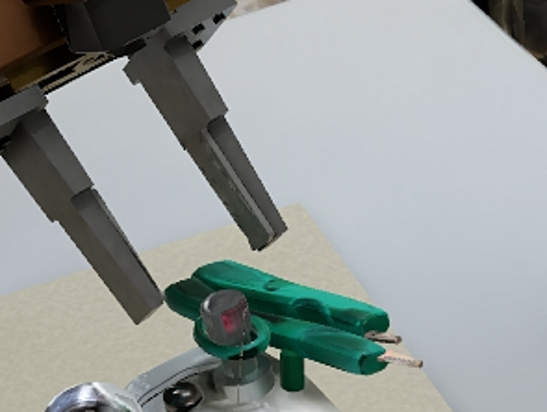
Prompt: Check whether the distance from the camera to pixel <338, 323> exceeds 27 centimetres. True or false?
Response: True

Prompt: What's the straight distance from pixel <290, 320> over to pixel <115, 396>, in centimetres? No need to be exact.
Response: 6 centimetres

Prompt: Pixel <228, 193> is how far from the camera, in centimetres? No need to be exact.
Response: 63 centimetres

Prompt: Pixel <310, 231> is it farther from camera than pixel <143, 82>? True or false?
Response: True

Prompt: Could you work out the distance between pixel <338, 323> and pixel <264, 279>, in centimetres? No need to be exact.
Response: 4 centimetres

Prompt: What's the range from the camera to pixel <290, 320>, in centimetres? No need to be exact.
Response: 59 centimetres

